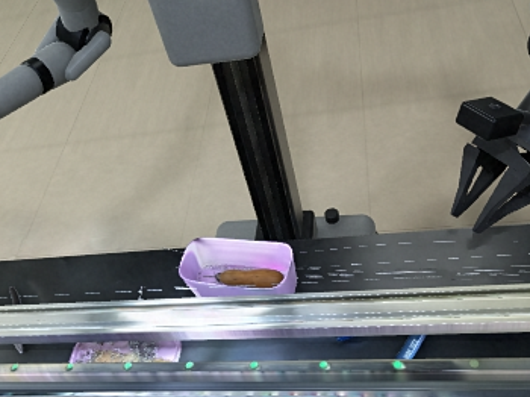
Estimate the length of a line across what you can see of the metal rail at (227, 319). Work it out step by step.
Physical span ≈ 4.5 cm
Edges: (226, 297), (228, 339)
Span in the image = sqrt((228 - 226)^2 + (339 - 297)^2) = 42 px
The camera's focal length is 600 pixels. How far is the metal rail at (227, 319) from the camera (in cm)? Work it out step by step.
Depth = focal length * physical span / span in the image = 600 * 4.5 / 42 = 64.3 cm
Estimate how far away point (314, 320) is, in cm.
60.7
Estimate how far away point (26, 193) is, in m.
2.465
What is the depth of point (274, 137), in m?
1.331
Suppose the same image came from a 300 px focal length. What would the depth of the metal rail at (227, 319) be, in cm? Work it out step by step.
Depth = focal length * physical span / span in the image = 300 * 4.5 / 42 = 32.1 cm
